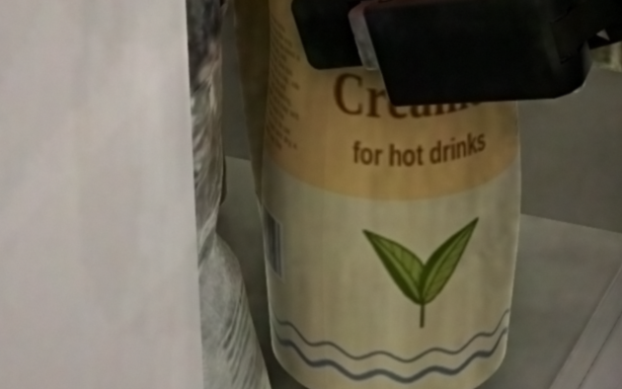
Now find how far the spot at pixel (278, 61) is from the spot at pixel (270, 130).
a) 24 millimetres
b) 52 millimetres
a

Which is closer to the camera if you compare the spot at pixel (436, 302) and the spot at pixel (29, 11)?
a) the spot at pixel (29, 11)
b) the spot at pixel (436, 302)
a

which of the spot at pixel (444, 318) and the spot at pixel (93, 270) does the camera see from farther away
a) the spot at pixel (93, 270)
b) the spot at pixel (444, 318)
b

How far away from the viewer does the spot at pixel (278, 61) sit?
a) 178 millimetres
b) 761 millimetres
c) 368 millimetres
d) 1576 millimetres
b

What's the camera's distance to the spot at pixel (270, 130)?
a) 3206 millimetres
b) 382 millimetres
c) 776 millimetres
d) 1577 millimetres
c

